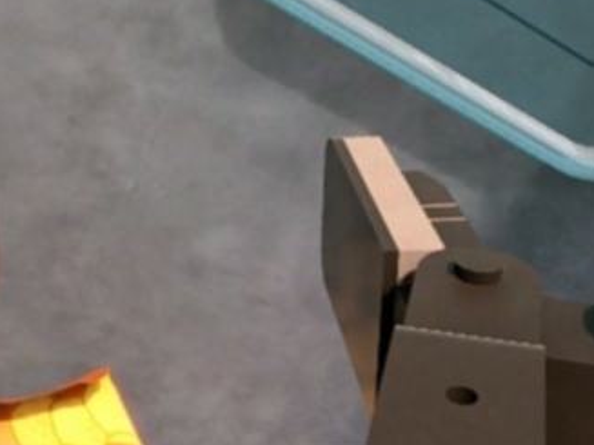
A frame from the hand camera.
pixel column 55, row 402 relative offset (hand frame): left 2.3 cm, down 8.7 cm, forward 8.7 cm
